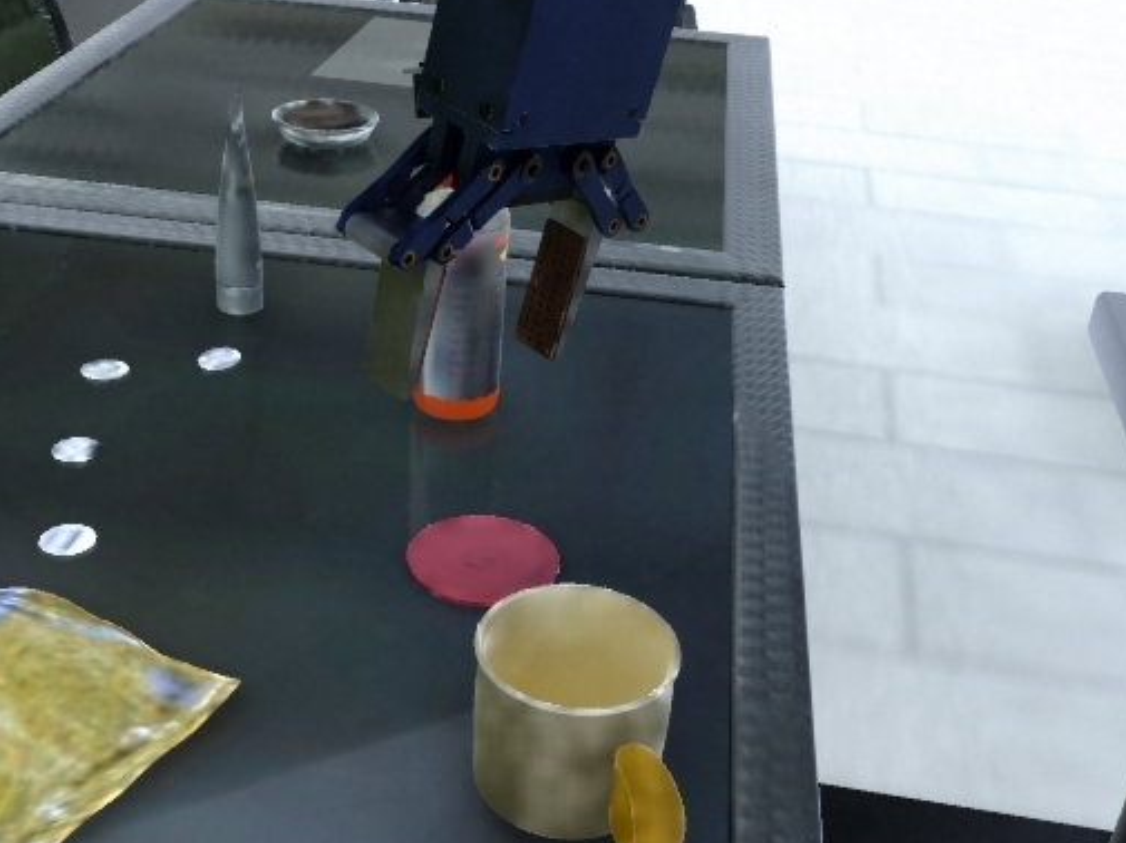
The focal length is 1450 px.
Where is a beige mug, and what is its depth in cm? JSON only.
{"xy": [580, 725], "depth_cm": 61.3}
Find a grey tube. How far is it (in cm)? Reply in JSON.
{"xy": [235, 208], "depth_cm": 104.5}
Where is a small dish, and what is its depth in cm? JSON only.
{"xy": [351, 119], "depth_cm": 144.7}
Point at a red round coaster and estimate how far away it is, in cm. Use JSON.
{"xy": [471, 565], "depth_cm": 82.6}
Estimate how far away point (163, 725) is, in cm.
68.8
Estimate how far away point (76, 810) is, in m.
0.637
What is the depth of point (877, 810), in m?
1.193
